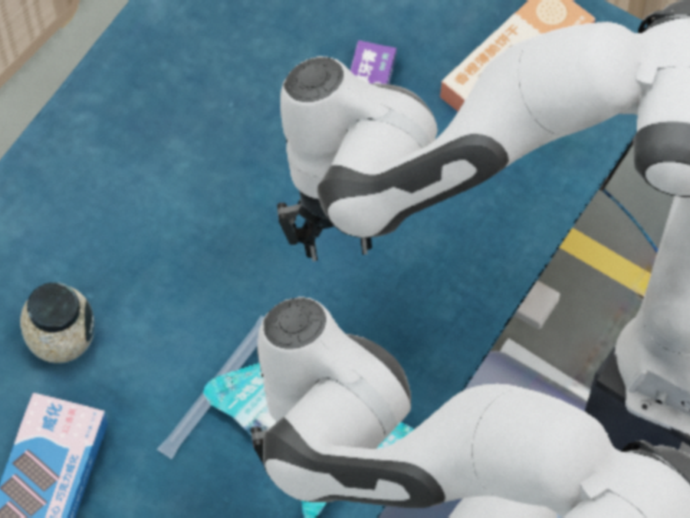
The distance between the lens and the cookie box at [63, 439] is 8.9 feet.
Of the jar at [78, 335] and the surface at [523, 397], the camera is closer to the surface at [523, 397].
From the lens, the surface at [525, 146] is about 7.5 feet away.
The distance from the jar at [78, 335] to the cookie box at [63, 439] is 0.5 feet.
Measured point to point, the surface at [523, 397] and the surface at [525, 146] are 1.1 feet apart.
